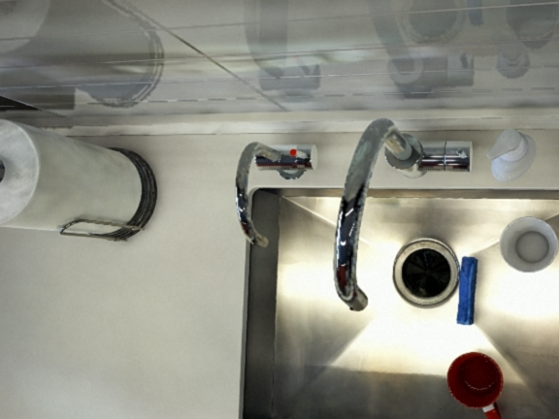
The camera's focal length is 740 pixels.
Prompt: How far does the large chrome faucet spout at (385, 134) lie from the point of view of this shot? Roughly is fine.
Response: 0.9 m

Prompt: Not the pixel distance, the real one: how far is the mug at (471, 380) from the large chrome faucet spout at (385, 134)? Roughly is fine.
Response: 0.6 m

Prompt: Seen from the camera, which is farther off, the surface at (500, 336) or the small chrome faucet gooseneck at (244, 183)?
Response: the surface at (500, 336)

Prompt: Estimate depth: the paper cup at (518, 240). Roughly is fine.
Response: 1.3 m

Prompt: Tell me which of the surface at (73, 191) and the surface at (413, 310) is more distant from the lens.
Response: the surface at (413, 310)

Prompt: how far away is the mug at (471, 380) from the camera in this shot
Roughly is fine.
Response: 1.3 m

